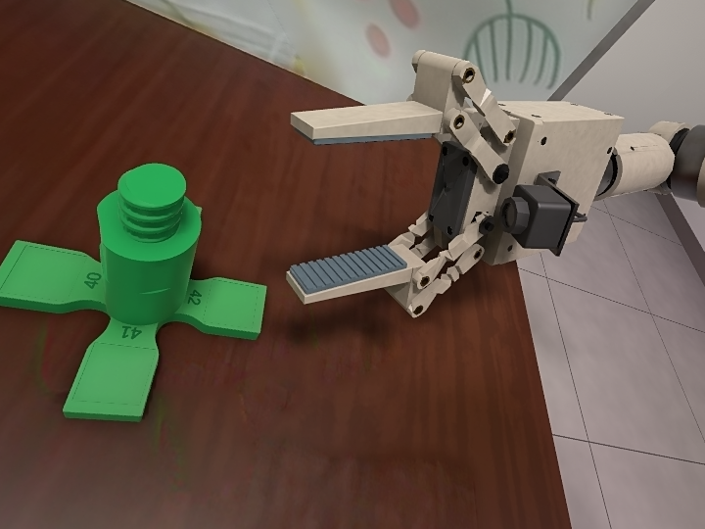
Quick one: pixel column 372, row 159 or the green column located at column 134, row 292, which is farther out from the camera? pixel column 372, row 159
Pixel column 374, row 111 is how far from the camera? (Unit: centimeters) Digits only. 16.1
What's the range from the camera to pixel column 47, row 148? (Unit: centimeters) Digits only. 27.9
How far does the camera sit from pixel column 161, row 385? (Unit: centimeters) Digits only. 23.6
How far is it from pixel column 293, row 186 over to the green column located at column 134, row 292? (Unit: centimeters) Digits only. 16.8
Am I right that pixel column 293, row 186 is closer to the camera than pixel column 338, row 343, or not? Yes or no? no
